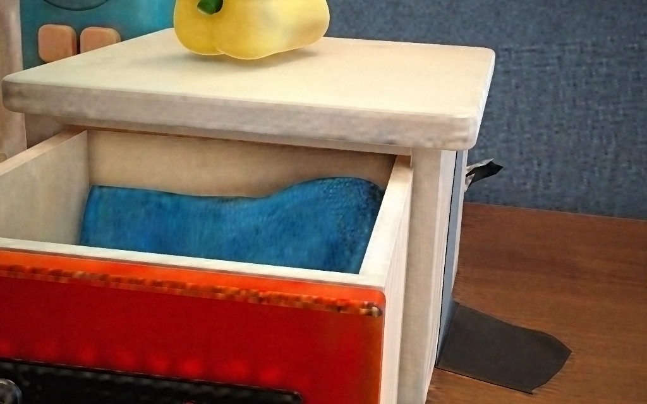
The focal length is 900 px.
A straight line from the surface at [611, 242] to the white drawer box at [438, 89] would be 21.0 cm long.
Of the surface at [618, 40] and the white drawer box at [438, 89], the one with the larger depth is the surface at [618, 40].
Between the surface at [66, 206] and the surface at [244, 139], the distance is 6.0 cm.
